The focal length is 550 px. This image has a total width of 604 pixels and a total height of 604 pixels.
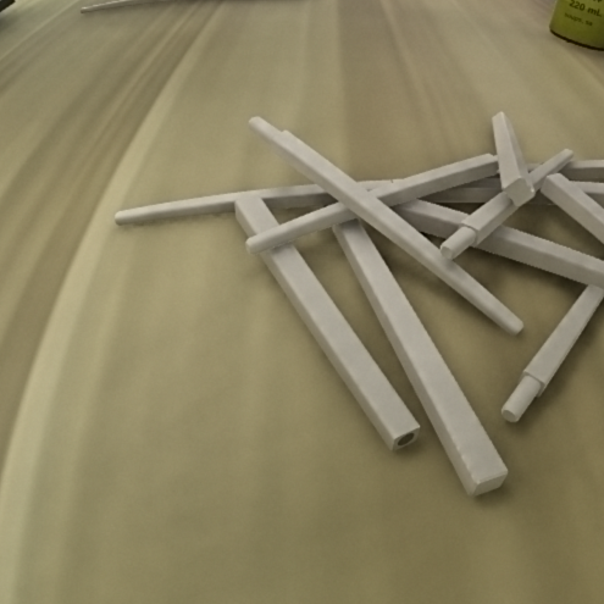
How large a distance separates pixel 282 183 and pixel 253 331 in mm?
63

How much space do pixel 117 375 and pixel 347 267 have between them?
63mm

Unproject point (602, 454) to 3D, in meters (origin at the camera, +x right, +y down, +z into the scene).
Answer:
(0.064, 0.031, 0.101)

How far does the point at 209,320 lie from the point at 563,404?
3.33 inches

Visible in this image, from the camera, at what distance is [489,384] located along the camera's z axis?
4.52 inches

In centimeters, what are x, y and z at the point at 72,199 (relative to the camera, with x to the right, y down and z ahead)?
(-7.7, -3.6, 17.2)

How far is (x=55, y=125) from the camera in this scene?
0.712 ft

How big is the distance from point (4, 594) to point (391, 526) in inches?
3.01

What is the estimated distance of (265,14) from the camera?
1.066 ft

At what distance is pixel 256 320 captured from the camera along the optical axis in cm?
13.0

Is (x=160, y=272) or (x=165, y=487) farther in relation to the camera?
(x=160, y=272)

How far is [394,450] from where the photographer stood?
0.104 meters

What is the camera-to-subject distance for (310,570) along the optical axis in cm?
8.7

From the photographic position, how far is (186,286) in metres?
0.139

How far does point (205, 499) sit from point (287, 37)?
0.264 meters

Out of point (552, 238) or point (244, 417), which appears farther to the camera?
point (552, 238)

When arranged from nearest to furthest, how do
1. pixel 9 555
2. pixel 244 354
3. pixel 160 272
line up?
pixel 9 555
pixel 244 354
pixel 160 272

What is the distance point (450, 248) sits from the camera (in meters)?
0.125

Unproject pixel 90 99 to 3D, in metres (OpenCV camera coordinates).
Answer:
(-0.100, -0.096, 0.234)

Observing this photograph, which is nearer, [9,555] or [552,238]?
[9,555]

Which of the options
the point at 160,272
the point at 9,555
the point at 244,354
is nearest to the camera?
the point at 9,555

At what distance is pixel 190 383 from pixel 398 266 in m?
0.062

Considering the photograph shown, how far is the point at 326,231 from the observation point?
0.154 m
